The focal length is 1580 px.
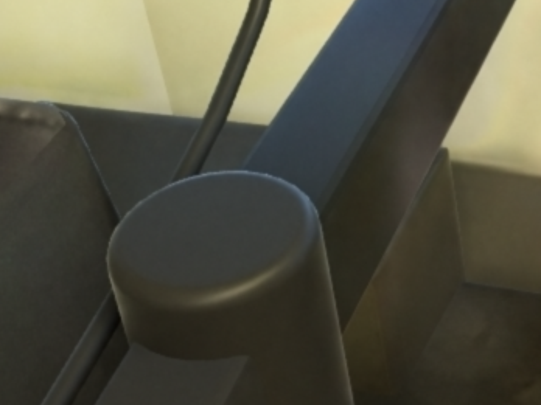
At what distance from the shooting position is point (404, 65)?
11.98 inches

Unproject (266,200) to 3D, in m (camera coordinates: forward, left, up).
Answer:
(0.254, 0.001, 0.000)

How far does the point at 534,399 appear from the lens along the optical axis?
1558 mm

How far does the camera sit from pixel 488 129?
172.0 cm

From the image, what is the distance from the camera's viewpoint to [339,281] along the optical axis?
27.7 cm

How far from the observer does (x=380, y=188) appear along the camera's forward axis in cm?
29.3

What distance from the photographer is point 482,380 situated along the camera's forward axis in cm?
159.2

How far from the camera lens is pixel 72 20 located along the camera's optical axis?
6.161 feet

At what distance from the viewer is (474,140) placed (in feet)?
5.701

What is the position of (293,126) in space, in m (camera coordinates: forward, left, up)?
(0.292, -0.004, 0.014)

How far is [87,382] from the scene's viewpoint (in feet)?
5.002

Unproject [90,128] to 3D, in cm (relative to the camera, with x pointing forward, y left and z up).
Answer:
(178.5, 19.8, 8.3)
